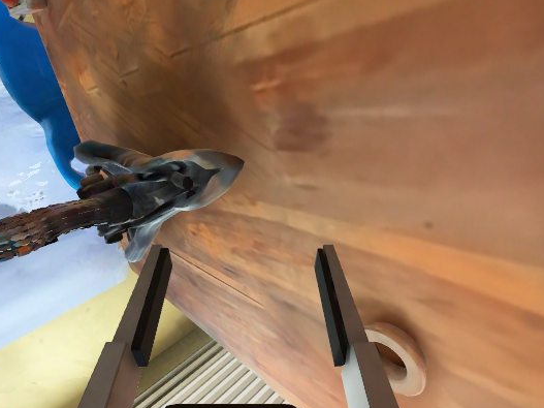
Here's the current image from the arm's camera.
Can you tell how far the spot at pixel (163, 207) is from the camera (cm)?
23.4 cm.
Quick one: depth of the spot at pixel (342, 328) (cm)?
10.8 cm.
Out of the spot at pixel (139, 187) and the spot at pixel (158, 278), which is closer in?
The spot at pixel (158, 278).
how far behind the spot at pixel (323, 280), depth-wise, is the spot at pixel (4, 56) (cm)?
42.0 cm.
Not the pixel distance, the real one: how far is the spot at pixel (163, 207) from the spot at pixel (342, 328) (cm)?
16.8 cm.
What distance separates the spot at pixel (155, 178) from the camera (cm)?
23.3 cm.
